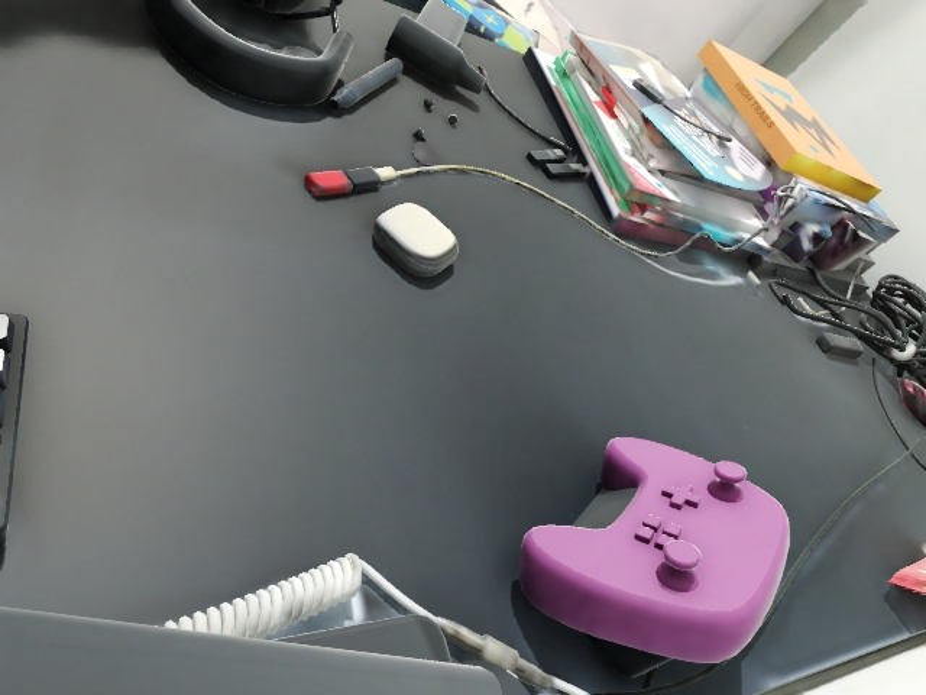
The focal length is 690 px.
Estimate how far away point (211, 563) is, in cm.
30.8
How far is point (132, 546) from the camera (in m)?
0.297
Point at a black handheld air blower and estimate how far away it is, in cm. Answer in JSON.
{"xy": [430, 38], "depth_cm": 67.3}
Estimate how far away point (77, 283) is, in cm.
36.1
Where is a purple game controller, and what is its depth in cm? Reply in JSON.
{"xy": [724, 536], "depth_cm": 36.5}
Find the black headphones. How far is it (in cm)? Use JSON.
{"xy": [224, 52], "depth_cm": 49.9}
